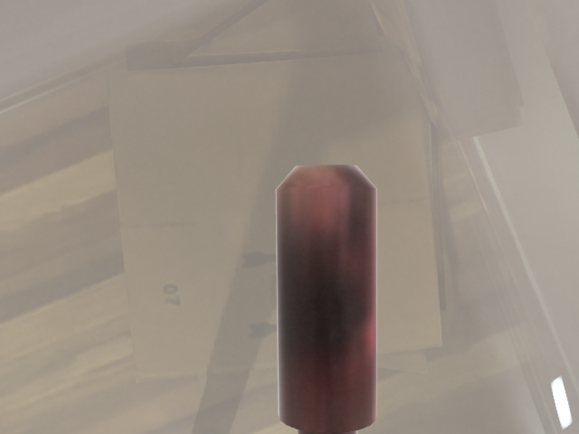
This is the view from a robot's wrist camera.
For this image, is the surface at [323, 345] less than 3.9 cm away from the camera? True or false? false
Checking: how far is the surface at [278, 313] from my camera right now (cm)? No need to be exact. approximately 8 cm
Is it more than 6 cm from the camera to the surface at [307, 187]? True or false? true
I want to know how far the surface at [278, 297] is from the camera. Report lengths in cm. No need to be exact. approximately 8 cm
